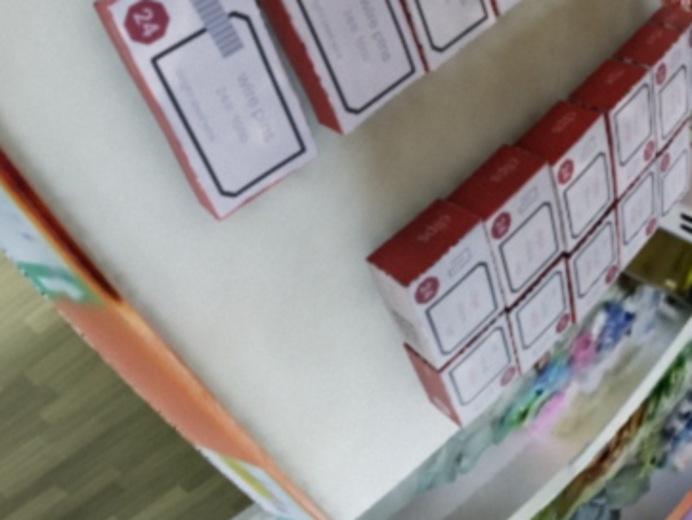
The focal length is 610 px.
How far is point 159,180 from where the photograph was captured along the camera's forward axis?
0.17m

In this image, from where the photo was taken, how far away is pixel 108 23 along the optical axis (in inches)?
5.18

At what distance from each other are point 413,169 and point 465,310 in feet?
0.19

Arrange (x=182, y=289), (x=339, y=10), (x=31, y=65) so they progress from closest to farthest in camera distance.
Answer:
(x=31, y=65)
(x=339, y=10)
(x=182, y=289)

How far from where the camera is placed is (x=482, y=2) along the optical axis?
0.19 m

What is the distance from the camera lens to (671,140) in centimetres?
29.2

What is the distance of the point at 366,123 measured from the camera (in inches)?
7.84

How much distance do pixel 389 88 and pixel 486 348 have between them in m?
0.13

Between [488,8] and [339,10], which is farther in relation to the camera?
[488,8]

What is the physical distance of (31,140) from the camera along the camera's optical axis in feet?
0.46

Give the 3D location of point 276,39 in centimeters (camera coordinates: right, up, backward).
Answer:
(-1.9, 6.3, -16.7)

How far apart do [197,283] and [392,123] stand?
85mm

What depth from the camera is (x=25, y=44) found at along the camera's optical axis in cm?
12.7

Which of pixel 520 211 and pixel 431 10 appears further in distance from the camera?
pixel 520 211

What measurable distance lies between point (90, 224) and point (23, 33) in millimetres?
56

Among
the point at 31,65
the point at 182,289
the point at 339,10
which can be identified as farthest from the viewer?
the point at 182,289

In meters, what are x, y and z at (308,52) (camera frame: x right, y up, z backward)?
(-0.009, 0.056, -0.158)

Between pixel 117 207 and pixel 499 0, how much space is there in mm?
142

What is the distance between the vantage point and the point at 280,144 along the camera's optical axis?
0.17 m

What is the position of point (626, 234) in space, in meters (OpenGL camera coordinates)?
(0.146, 0.011, -0.296)

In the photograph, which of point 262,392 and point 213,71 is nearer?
point 213,71

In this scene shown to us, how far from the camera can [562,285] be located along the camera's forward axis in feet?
0.90

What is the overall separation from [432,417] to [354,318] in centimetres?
9.8
